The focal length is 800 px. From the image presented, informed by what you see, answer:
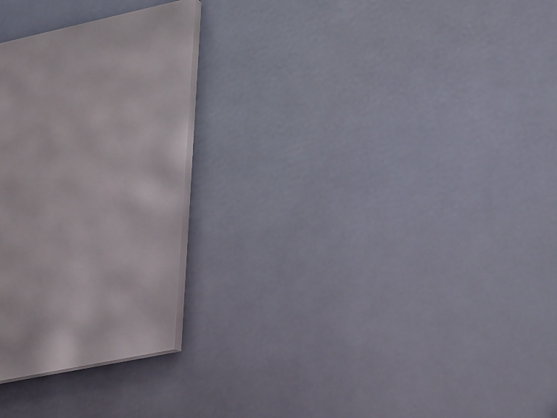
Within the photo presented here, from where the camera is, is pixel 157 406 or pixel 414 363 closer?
pixel 414 363

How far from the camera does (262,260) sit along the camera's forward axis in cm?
22.4

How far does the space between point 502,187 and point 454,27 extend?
5.0 cm

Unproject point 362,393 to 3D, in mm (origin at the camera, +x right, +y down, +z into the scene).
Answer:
(21, 47, 203)

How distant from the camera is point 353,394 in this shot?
0.204 metres

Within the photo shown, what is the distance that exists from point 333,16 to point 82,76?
8.4 centimetres

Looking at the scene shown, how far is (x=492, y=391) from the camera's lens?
193 mm

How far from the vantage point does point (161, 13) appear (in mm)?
258

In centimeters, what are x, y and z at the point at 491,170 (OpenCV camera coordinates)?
(5.6, -1.0, 20.9)

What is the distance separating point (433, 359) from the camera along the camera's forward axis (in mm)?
200

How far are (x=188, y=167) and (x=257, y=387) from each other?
6.9cm

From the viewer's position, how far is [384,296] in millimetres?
209

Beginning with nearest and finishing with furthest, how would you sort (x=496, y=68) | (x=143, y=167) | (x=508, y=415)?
(x=508, y=415), (x=496, y=68), (x=143, y=167)

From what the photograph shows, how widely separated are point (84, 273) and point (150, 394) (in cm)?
4.2

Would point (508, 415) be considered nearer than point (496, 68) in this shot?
Yes

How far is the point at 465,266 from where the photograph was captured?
0.670ft

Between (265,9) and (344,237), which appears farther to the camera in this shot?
(265,9)

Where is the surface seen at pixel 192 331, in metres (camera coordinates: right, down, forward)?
(-0.024, 0.034, 0.225)

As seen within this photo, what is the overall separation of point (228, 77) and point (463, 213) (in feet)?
0.280

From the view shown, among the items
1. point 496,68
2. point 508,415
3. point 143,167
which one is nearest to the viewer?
point 508,415

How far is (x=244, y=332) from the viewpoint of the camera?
0.219m

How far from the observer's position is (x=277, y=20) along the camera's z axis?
0.247 meters
